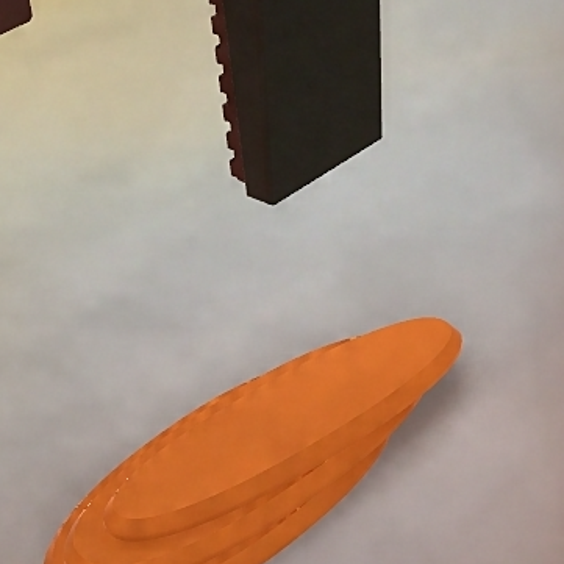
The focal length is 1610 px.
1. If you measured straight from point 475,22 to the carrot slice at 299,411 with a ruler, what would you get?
16 cm.
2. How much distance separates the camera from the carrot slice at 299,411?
24 cm.
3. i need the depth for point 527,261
29 cm.
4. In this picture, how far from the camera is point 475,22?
38 cm.
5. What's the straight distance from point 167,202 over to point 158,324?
4 cm.
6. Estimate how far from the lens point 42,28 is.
40 cm.
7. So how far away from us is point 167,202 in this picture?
32 cm.
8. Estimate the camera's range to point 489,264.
29 cm.
